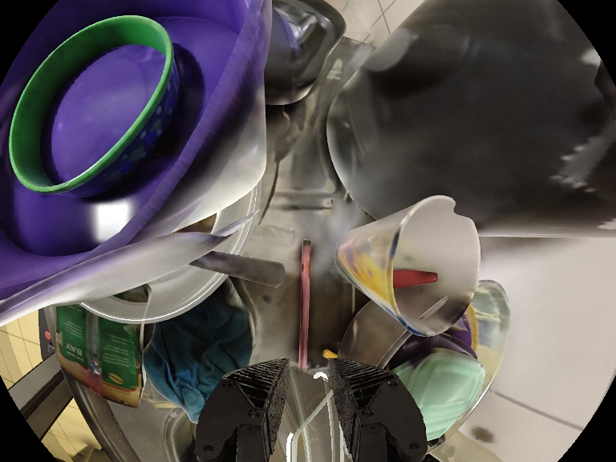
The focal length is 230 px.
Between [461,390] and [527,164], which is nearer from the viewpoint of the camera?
[527,164]

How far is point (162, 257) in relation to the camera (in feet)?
0.103

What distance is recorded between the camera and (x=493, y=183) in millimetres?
91

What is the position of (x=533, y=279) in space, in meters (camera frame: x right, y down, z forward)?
(0.281, 0.060, 0.190)

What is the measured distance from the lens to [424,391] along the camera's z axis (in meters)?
0.149

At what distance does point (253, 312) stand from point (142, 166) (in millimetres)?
161

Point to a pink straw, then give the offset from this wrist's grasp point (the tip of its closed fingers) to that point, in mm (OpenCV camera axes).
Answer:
(305, 252), offset (-3, -67, 77)

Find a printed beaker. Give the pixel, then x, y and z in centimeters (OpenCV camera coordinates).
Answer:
[422,248], at (9.8, 1.5, 18.4)

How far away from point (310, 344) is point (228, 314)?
0.324 ft

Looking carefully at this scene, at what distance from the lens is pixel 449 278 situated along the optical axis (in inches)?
6.07

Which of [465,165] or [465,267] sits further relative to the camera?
[465,267]

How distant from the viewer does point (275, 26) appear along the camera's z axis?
6.27 inches

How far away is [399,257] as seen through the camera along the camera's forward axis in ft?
0.693

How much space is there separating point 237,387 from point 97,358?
183 mm

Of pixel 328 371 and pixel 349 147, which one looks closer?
pixel 349 147

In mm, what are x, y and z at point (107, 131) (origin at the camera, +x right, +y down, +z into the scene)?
(-95, -47, 75)

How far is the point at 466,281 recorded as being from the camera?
0.458 ft

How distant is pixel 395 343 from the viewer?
0.135m

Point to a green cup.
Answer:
[136,34]

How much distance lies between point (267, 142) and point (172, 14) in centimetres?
14.4
